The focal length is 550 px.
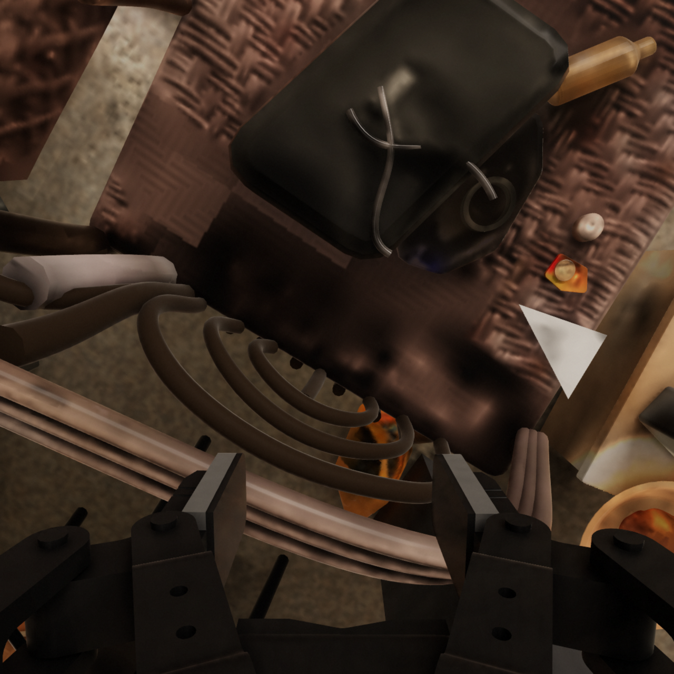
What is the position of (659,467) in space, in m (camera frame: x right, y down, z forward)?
(0.411, 0.167, 0.699)

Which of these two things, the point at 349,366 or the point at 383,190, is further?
the point at 349,366

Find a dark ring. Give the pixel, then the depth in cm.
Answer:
[507,187], 46.7 cm

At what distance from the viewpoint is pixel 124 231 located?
521 millimetres

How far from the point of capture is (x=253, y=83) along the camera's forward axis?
49.8 cm

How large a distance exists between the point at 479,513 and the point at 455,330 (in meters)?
0.42

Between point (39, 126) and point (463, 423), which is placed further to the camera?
point (463, 423)

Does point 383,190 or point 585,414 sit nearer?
point 383,190

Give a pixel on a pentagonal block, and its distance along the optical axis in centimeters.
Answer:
[565, 271], 50.8 centimeters

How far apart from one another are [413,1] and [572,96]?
16.0cm

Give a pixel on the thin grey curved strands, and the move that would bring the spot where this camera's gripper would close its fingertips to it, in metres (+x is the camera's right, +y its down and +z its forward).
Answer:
(351, 117), offset (0.010, -0.210, 0.271)

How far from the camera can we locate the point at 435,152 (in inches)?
16.63

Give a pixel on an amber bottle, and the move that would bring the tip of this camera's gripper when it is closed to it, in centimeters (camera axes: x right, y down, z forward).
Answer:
(578,80), offset (20.1, -25.6, 30.9)

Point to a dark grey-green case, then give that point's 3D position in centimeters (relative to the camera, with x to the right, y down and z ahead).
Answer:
(500,68), at (12.3, -20.2, 41.2)

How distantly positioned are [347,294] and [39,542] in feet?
1.44

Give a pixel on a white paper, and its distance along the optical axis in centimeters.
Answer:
(572, 354), 52.2 centimeters

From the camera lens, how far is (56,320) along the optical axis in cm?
32.6

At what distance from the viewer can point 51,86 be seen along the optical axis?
0.36 metres

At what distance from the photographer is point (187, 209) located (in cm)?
51.6

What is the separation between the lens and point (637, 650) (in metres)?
0.10

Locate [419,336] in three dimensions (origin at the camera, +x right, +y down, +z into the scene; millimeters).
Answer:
(80, 0, 530)

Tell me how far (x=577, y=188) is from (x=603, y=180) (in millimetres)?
24

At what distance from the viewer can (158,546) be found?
0.321 feet
